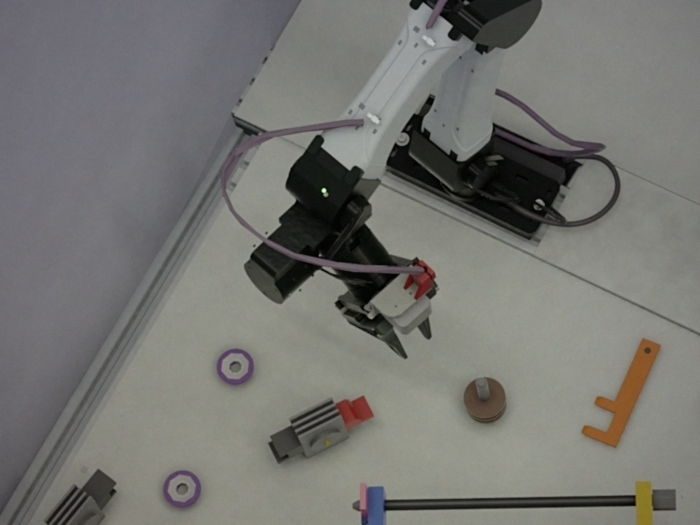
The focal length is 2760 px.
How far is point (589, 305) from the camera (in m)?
3.085
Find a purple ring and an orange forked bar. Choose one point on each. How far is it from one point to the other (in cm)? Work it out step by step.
Purple ring: at (171, 493), depth ≈ 304.9 cm
Orange forked bar: at (623, 406), depth ≈ 303.3 cm
Difference in the image plane ≈ 50.6 cm
Depth difference = 304.9 − 303.3 = 1.6 cm
Distance = √(difference in the image plane² + depth difference²) = √(50.6² + 1.6²) = 50.6 cm
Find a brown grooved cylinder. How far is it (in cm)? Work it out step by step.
Position in the image: (491, 394)
Opposite edges: (464, 404), (505, 396)
Span in the image = √((505 − 464)² + (404 − 396)²) = 42 px
Real span ≈ 4.5 cm
Distance = focal length × real span ÷ span in the image = 2760 × 4.5 ÷ 42 = 295.7 cm
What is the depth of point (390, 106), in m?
2.745
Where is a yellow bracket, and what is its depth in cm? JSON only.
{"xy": [645, 503], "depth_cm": 281.3}
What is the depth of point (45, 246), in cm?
288.6
